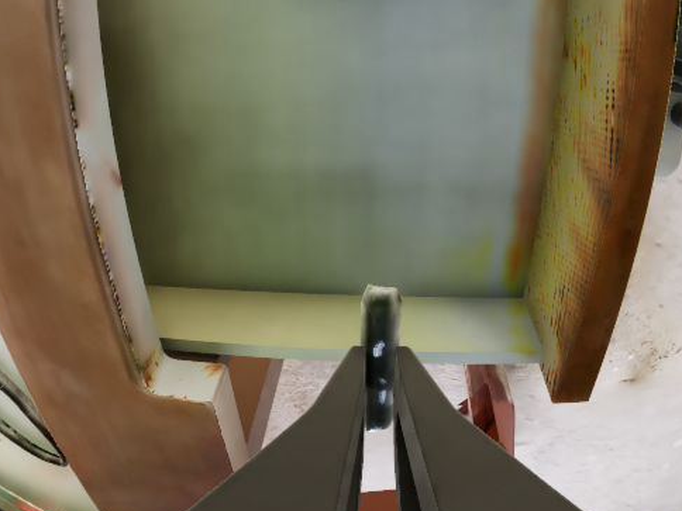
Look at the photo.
Find which of the surface at (423, 173) and the surface at (38, 133) lies farther from the camera. Tell me briefly.
=> Looks like the surface at (423, 173).
How far are the surface at (38, 133) and the surface at (413, 307) from each other? Tell me briefly.
=> Close to 6.0 in.
Find the depth of the surface at (2, 324). Answer in a sentence.
=> I'd say 6.5 in.
Quick one: depth of the surface at (213, 168)? Tell me briefly.
=> Around 7.5 in.
Which one is less deep in the scene, the surface at (413, 307) or the surface at (341, 368)? Tell me briefly.
=> The surface at (341, 368).
